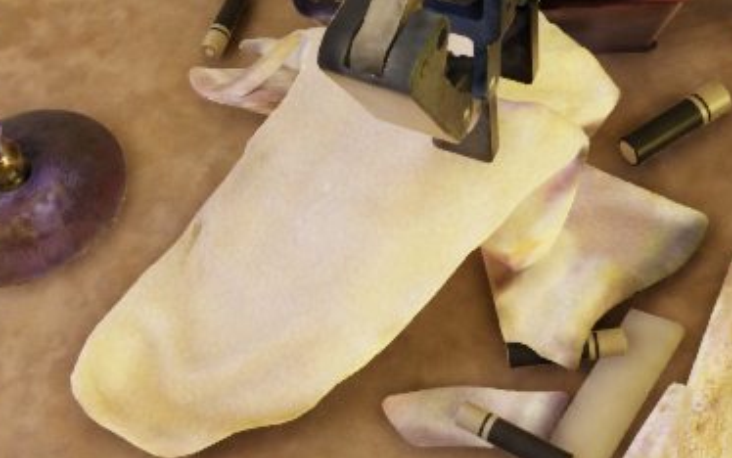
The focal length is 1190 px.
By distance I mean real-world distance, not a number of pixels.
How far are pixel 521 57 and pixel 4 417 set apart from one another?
0.246 metres

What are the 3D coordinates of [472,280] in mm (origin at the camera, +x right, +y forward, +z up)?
(42, 475, -21)

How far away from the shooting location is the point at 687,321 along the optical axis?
45.2 cm

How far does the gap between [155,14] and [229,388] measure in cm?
22.4

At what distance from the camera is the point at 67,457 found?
18.06 inches

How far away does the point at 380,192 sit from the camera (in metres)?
0.405

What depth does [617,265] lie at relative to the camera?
45.2cm

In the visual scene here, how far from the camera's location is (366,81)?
291 mm

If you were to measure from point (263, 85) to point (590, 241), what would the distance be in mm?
158

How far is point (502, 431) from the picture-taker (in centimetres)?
42.8

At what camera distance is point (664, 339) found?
0.446 meters

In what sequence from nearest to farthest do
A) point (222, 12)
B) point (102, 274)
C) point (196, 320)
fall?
point (196, 320) → point (102, 274) → point (222, 12)

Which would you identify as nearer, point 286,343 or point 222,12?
point 286,343

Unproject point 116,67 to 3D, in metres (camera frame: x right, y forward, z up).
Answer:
(-0.119, 0.568, 0.077)

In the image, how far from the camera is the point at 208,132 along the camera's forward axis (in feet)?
1.764

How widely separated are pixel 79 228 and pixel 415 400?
6.54 inches

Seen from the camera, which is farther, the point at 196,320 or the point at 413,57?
the point at 196,320
